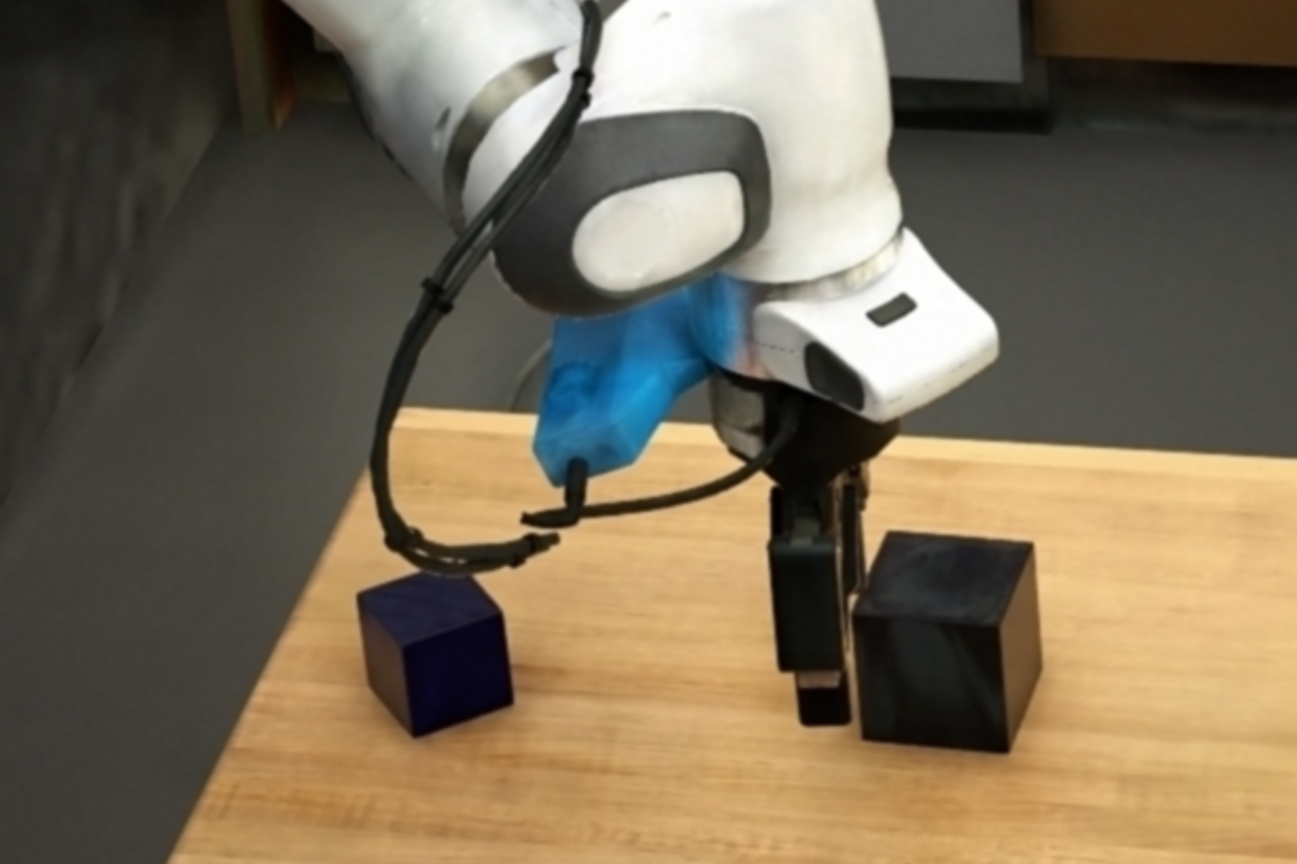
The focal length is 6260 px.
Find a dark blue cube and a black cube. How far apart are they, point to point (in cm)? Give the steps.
Dark blue cube: at (434, 627), depth ≈ 271.9 cm
Black cube: at (941, 603), depth ≈ 267.6 cm
Gap across the image ≈ 22.0 cm
Depth gap = 271.9 - 267.6 = 4.3 cm
Straight-line distance = sqrt(gap across the image^2 + depth gap^2) = sqrt(22.0^2 + 4.3^2) = 22.4 cm
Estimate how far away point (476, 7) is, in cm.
242.3
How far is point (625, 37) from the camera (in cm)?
237.2
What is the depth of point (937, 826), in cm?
265.6
